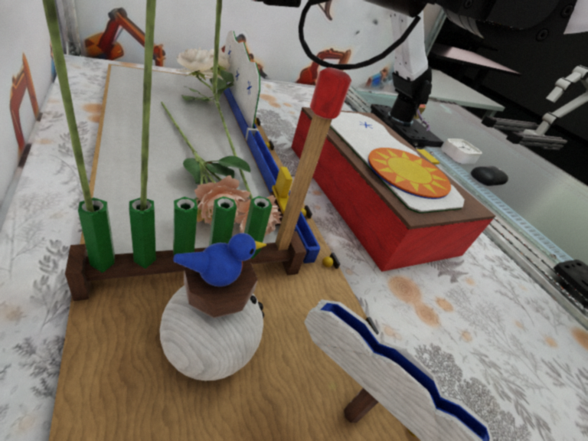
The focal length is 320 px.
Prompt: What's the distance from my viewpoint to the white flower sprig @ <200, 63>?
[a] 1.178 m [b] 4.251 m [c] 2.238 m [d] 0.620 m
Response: d

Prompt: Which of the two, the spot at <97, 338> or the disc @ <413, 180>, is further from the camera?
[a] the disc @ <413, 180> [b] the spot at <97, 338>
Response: a

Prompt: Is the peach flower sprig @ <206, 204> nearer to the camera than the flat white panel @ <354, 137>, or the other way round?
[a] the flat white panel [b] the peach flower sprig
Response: b

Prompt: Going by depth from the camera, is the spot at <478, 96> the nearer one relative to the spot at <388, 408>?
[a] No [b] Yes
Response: a

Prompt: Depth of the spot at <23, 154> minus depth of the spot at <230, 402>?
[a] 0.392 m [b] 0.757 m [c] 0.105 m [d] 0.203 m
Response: d

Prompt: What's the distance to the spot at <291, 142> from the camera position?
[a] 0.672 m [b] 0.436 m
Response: a

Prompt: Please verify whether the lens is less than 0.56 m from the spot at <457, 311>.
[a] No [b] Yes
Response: b

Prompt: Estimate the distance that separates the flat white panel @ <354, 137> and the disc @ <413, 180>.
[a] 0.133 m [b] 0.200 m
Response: a

